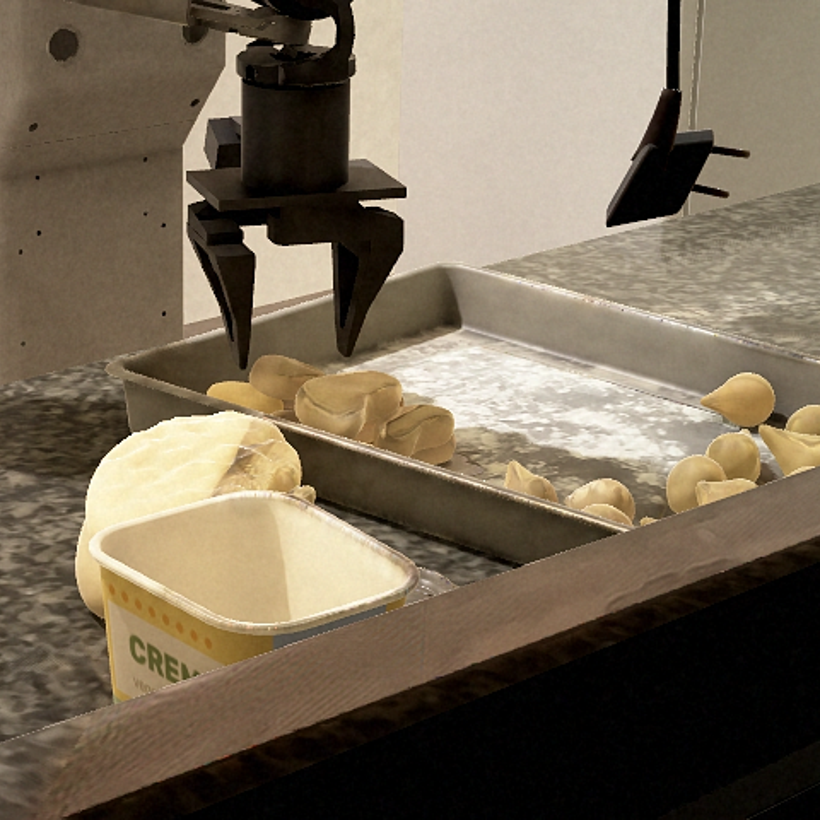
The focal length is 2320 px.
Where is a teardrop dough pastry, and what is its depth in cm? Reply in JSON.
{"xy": [742, 400], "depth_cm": 129.2}
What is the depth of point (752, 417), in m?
1.294
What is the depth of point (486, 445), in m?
1.274
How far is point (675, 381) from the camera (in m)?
1.361
